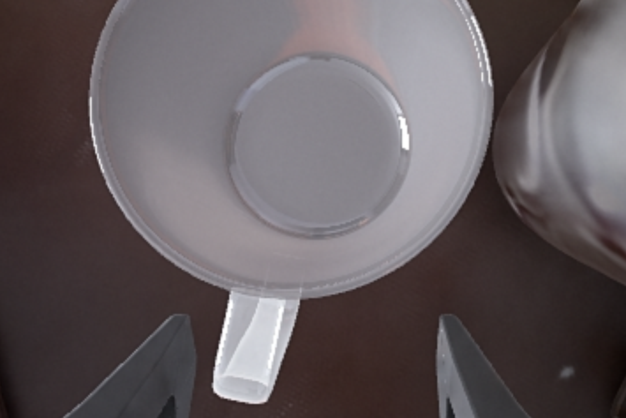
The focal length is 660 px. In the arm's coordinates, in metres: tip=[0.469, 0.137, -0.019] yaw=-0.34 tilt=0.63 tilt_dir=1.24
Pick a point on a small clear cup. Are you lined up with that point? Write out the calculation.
Small clear cup: pixel (284, 87)
Going straight down, the gripper lands at: (334, 286)
Gap right in the image ≈ -0.015 m
Gap up in the image ≈ 0.061 m
Image right, in the arm's axes = (cos(yaw), sin(yaw)) = (cos(-0.34), sin(-0.34)) = (0.943, -0.333)
Image up, in the arm's axes = (-sin(yaw), cos(yaw)) = (0.333, 0.943)
Move = gap right × image right + gap up × image up = -0.015 × (0.943, -0.333) + 0.061 × (0.333, 0.943) = (0.006, 0.063) m
New position = tip + move = (0.469, 0.137) + (0.006, 0.063) = (0.475, 0.200) m
Length of the move = √(0.006² + 0.063²) = 0.063 m
Lined up (within 0.02 m)? 0.063 ≥ 0.02, so no
